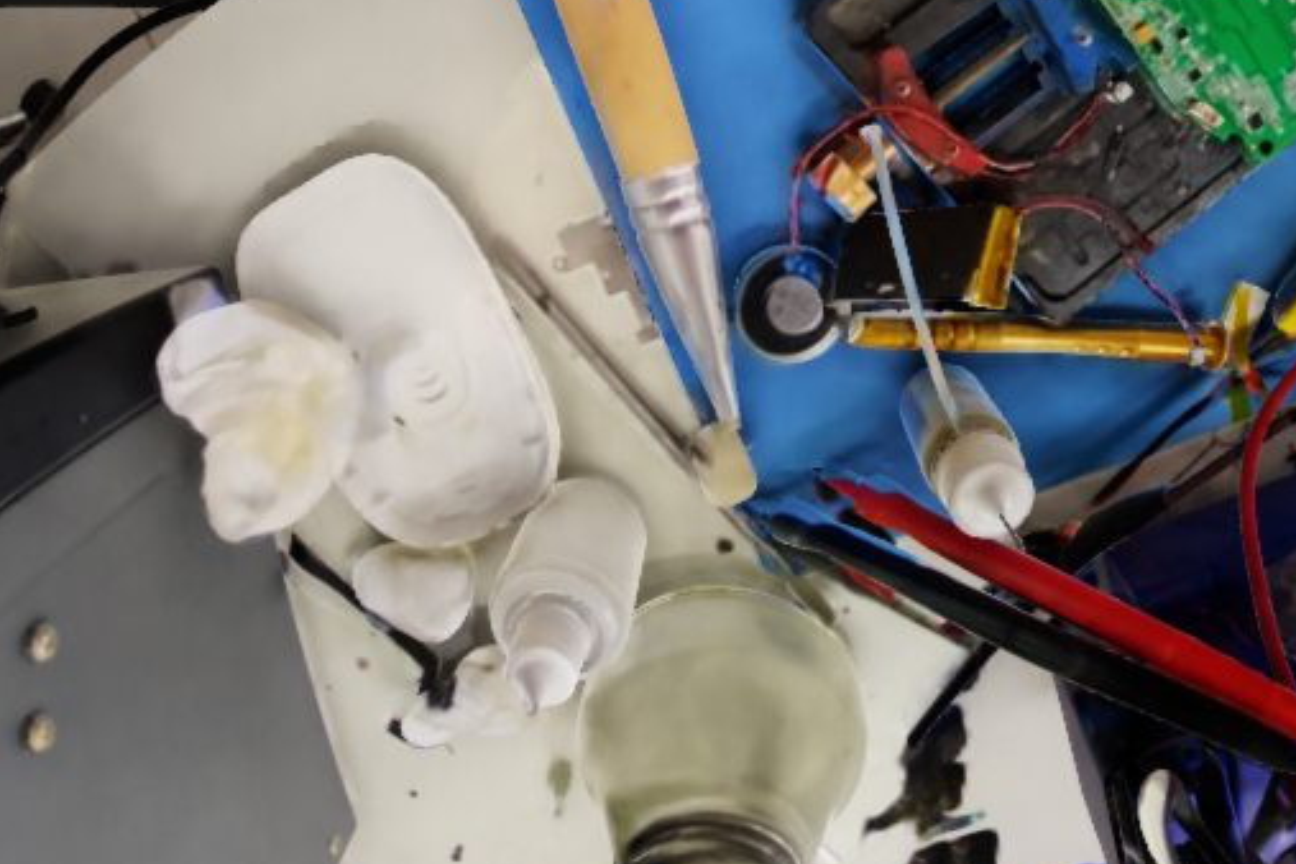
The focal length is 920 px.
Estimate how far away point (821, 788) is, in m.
0.22
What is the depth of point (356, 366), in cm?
21.4
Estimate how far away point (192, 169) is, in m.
0.20
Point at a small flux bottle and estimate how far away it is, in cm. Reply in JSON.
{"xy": [934, 394], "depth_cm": 20.9}
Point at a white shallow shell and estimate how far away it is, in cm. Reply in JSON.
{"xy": [448, 415], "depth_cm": 22.6}
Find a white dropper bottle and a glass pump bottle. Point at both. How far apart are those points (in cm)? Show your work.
White dropper bottle: at (561, 543), depth ≈ 20.8 cm
Glass pump bottle: at (681, 683), depth ≈ 22.5 cm
Difference across the image ≈ 4.3 cm
Depth difference = 22.5 − 20.8 = 1.7 cm
Distance = √(difference across the image² + depth difference²) = √(4.3² + 1.7²) = 4.6 cm
